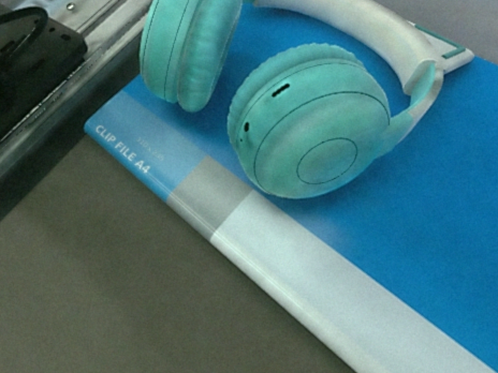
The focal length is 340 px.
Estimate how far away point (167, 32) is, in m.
0.19
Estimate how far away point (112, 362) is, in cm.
20.4
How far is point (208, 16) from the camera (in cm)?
18.5
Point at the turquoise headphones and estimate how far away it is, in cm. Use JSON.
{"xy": [332, 115], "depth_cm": 15.3}
